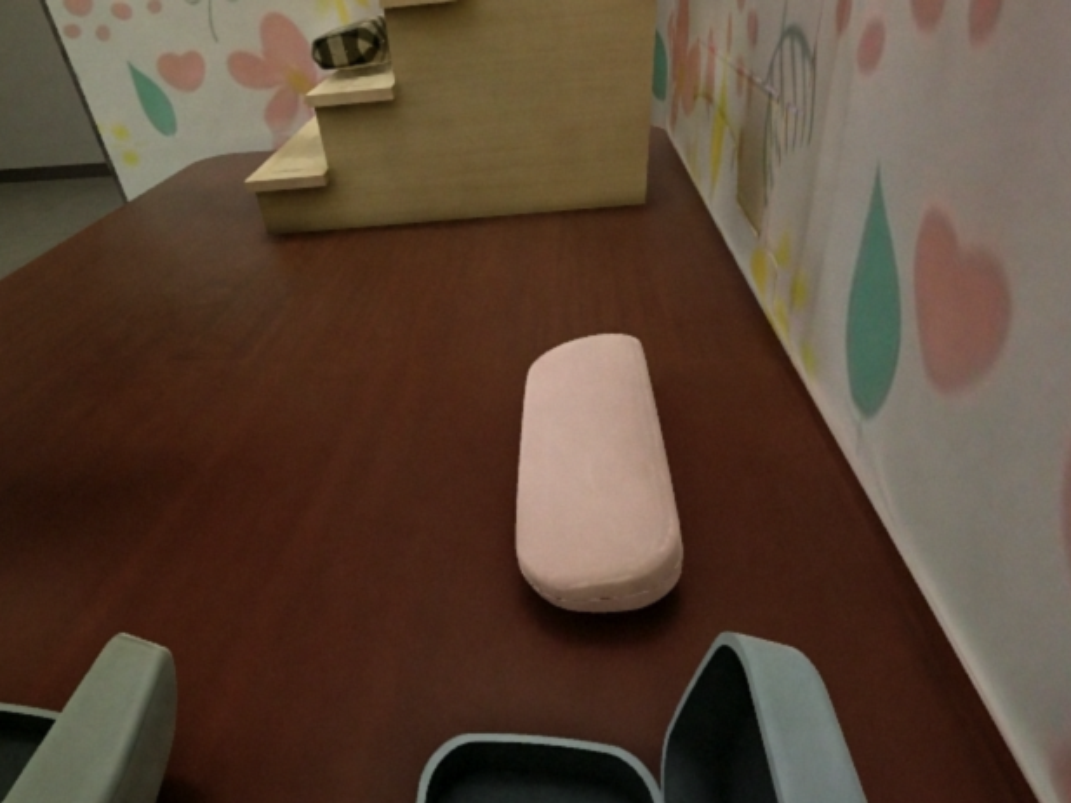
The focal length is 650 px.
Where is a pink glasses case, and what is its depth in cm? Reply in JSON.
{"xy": [605, 452], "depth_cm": 23.8}
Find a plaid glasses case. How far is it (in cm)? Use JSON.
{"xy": [332, 47], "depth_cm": 53.9}
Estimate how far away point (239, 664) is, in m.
0.22
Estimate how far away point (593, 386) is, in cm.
27.5
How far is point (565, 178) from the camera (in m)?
0.55
